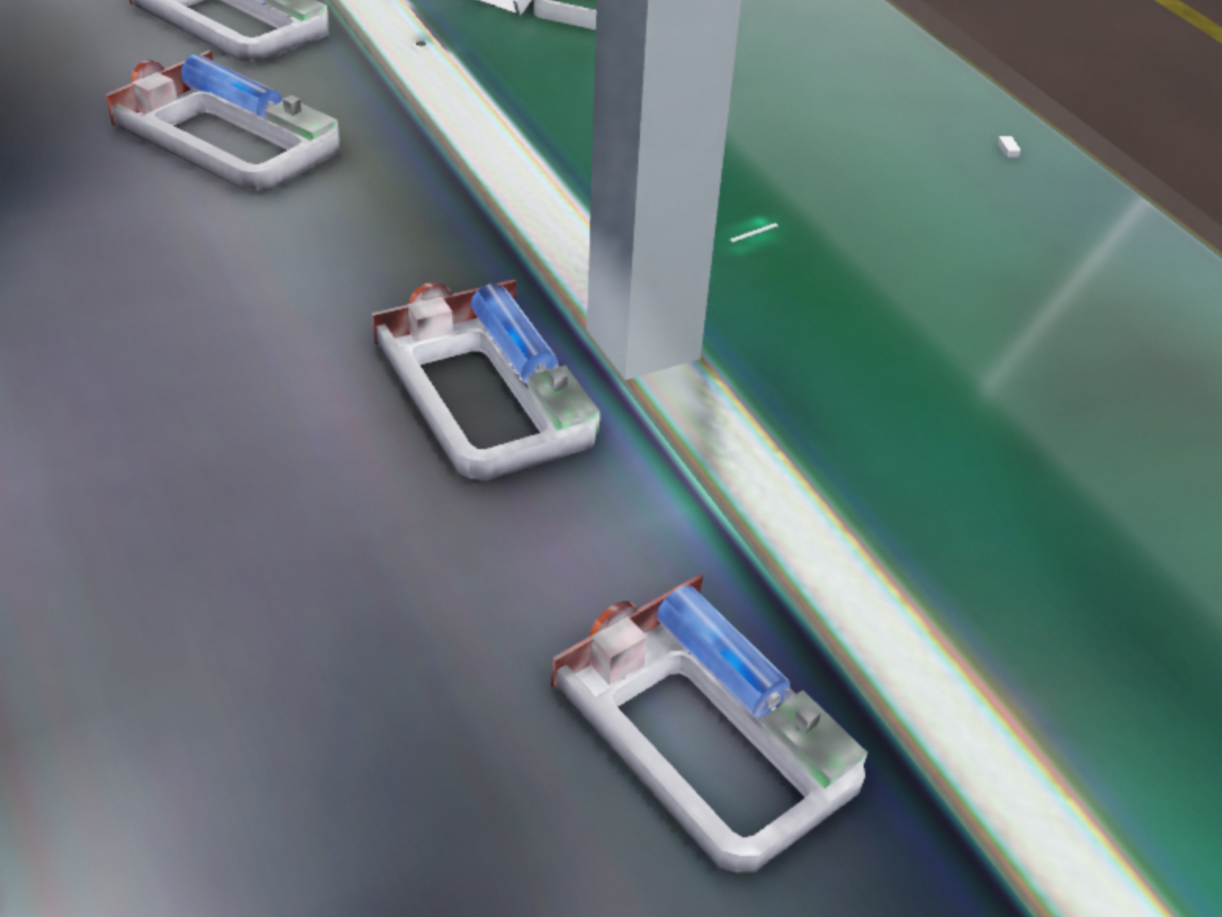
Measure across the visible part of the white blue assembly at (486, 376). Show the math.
True span ~ 6.1 cm
Opposite edges: (423, 417), (544, 341)
Span in pixels = sqrt((544 - 423)**2 + (417 - 341)**2) = 143 px
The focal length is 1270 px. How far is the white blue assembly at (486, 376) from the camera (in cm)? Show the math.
Depth = focal length * true span / span in pixels = 1270 * 6.1 / 143 = 54.2 cm
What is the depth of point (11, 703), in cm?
41.3
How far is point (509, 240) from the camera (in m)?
0.623
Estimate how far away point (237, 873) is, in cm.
38.4
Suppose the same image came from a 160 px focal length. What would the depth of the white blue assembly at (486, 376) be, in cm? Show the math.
Depth = focal length * true span / span in pixels = 160 * 6.1 / 143 = 6.8 cm
